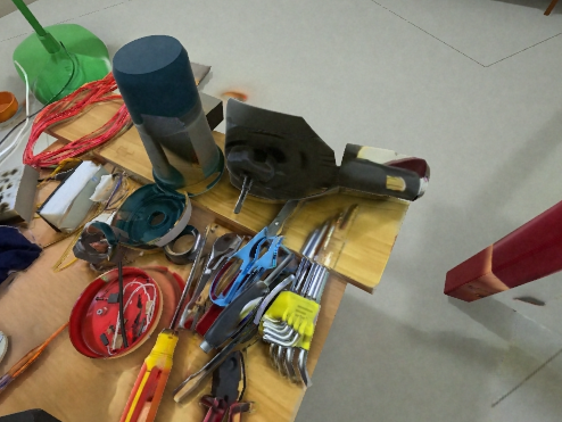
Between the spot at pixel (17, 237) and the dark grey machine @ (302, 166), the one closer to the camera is the dark grey machine @ (302, 166).
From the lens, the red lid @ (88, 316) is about 0.355 m away.
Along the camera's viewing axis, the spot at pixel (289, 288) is 0.348 m out.
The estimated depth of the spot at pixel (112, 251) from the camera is 0.371 m.
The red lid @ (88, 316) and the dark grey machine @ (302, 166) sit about 0.339 m from each other.
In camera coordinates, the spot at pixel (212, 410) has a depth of 0.280 m.
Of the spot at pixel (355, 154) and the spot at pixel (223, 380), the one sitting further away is the spot at pixel (355, 154).
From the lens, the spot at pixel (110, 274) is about 0.373 m away.
